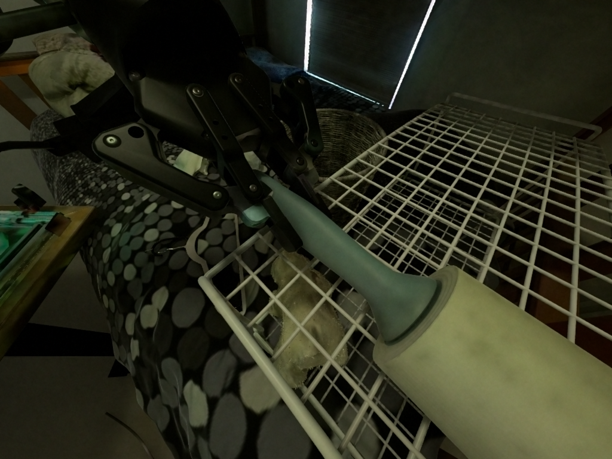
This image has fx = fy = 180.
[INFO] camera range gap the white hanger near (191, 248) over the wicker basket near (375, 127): 0.066 m.
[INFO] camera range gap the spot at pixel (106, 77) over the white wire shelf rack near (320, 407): 0.565 m.
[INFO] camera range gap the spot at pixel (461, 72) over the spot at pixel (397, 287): 0.825 m.
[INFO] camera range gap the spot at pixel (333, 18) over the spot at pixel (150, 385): 0.663 m.
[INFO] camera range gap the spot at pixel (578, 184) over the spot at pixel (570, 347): 0.150 m.
